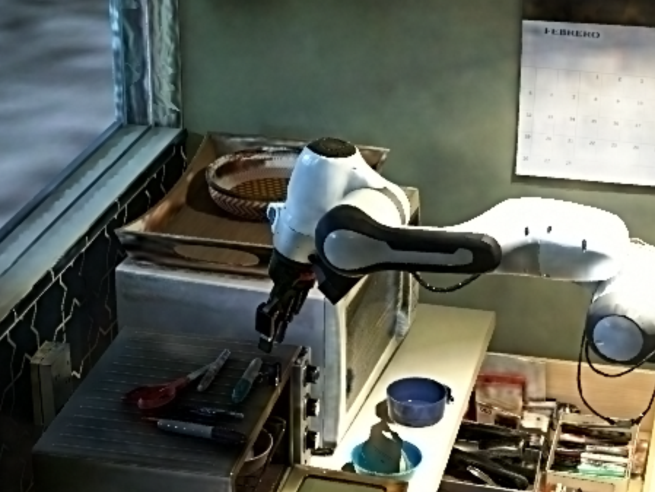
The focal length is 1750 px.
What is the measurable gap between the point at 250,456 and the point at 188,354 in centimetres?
20.0

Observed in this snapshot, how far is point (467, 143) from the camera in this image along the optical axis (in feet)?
11.070

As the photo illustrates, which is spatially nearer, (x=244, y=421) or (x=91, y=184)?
(x=244, y=421)

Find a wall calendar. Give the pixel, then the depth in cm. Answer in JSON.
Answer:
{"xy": [613, 47], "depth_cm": 321.4}

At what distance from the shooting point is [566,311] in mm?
3463

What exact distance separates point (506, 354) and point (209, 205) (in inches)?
27.66

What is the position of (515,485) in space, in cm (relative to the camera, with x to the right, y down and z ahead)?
(34.9, 44.3, 322.6)

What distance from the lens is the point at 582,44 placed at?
10.584 ft

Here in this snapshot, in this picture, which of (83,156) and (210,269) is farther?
(83,156)

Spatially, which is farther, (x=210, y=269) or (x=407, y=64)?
(x=407, y=64)

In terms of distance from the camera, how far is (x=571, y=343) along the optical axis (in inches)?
137.35

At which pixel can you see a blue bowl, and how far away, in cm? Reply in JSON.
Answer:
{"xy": [419, 393], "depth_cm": 314.6}

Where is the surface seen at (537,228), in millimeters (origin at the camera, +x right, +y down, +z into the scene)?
(286, -24, 2372)

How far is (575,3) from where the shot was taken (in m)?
3.200

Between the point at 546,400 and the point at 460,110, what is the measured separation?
0.610 m

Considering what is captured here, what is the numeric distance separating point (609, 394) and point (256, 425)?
3.609 feet

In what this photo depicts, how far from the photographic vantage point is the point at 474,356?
10.896ft

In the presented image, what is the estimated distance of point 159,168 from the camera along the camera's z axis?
3376 mm

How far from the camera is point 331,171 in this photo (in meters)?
2.466
